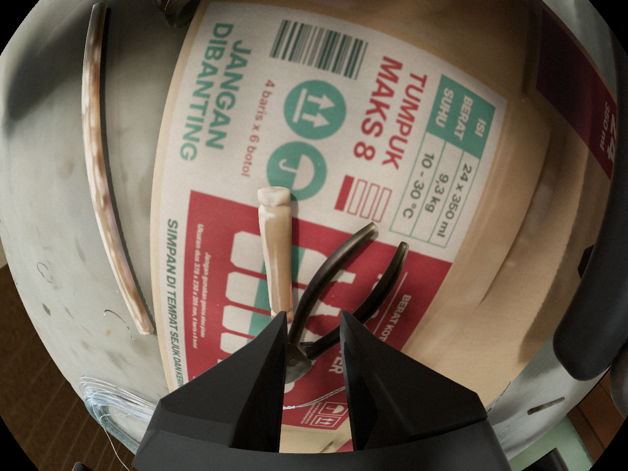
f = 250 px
Prompt: What distance separates the long light wooden stick @ [92, 135] from the camera, in inches? No need to be exact.
Response: 4 inches

Prompt: Range to the dark pliers @ [294, 365], in inches? No need to be exact.
Response: 7 inches

Prompt: The silver wire coil @ [96, 397] is how far from the camera, in inches? No need to be exact.
Response: 9 inches

Prompt: Find the distance between the spot at pixel [364, 349] and the camera. Answer in inches. No need to be exact.
Response: 3 inches

Prompt: Which of the two, the spot at pixel [495, 83] or the spot at pixel [479, 430], is further from the camera?
Response: the spot at pixel [495, 83]

Prompt: What's the range from the camera to the spot at pixel [308, 34], in inches? No need to be exact.
Response: 4 inches

Prompt: What's the depth to the spot at pixel [334, 320], in inches? No need to be exact.
Response: 6 inches

